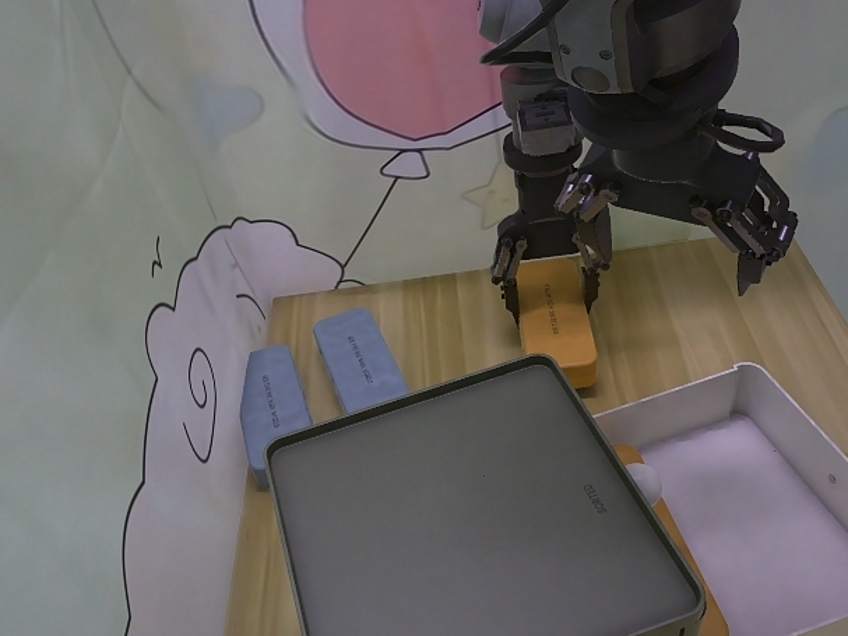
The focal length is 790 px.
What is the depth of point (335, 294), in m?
0.94
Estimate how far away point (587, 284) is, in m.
0.77
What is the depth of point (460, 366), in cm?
82.3
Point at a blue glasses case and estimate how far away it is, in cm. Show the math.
Position in the image: (354, 333)
Edge pixels: (327, 371), (388, 347)
Size in pixels = √((388 − 327)² + (371 − 347)²) = 66 px
Physical size ≈ 6.7 cm
Depth = focal length × physical size ÷ size in pixels = 790 × 6.7 ÷ 66 = 80.2 cm
